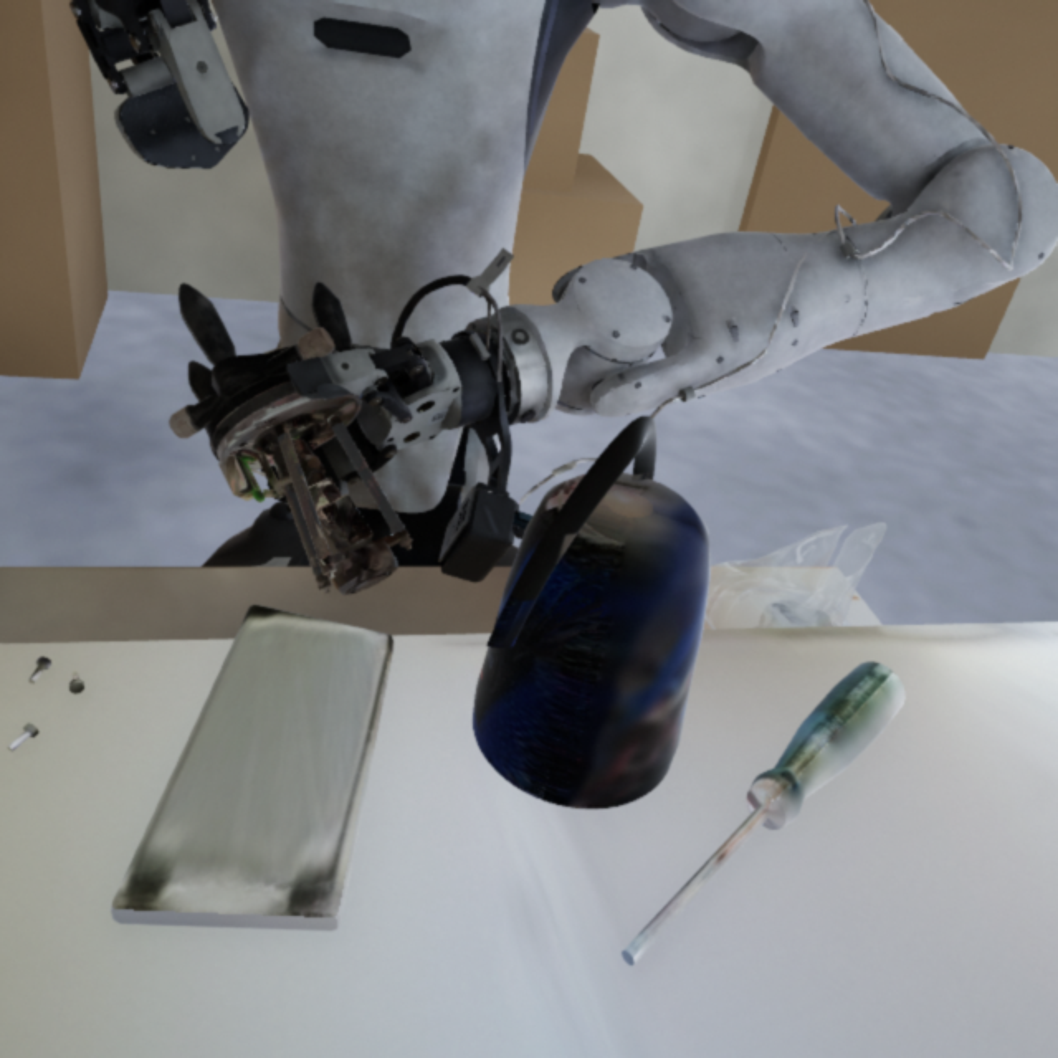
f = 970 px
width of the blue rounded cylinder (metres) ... 0.08
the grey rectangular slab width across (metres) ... 0.08
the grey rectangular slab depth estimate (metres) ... 0.37
